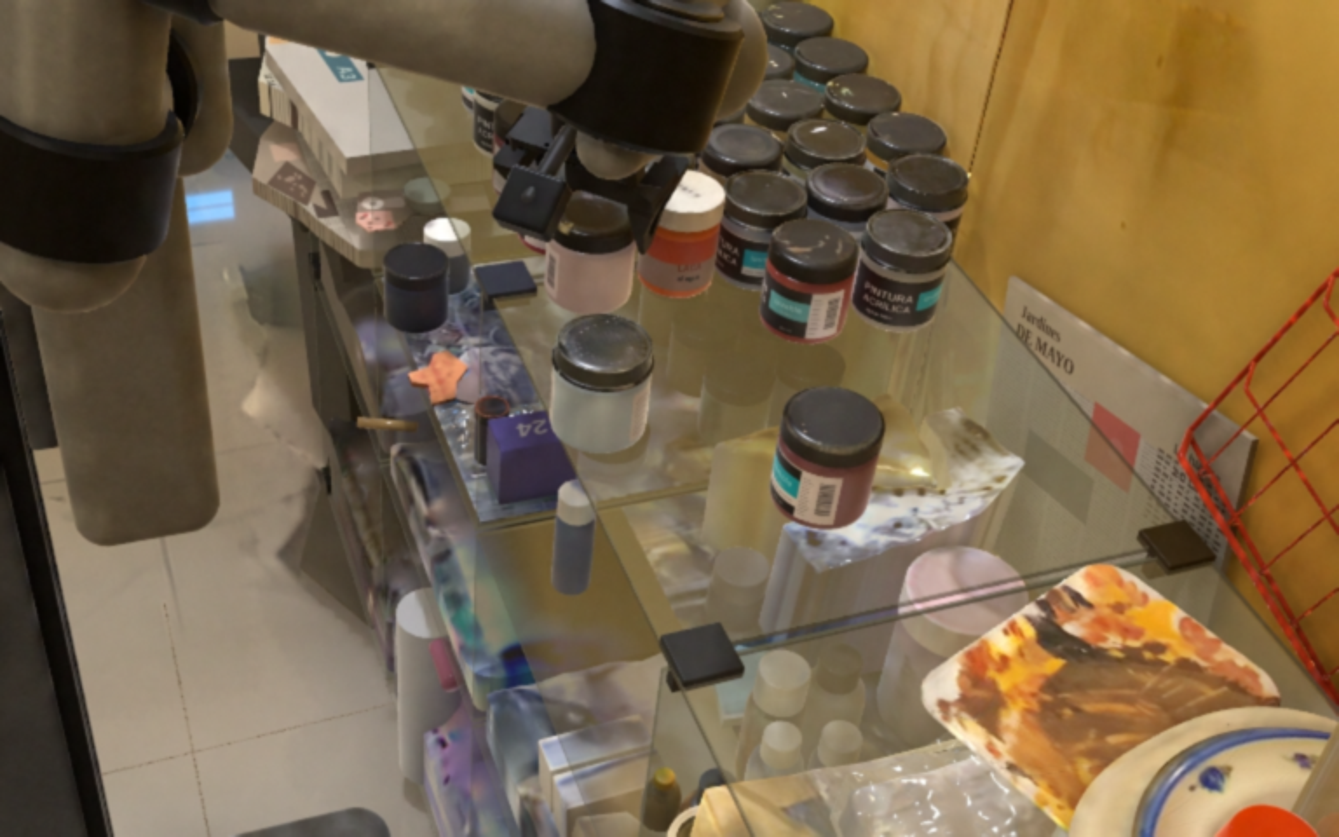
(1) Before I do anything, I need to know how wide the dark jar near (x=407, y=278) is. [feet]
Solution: 0.2
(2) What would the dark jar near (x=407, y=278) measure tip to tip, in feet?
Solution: 0.3
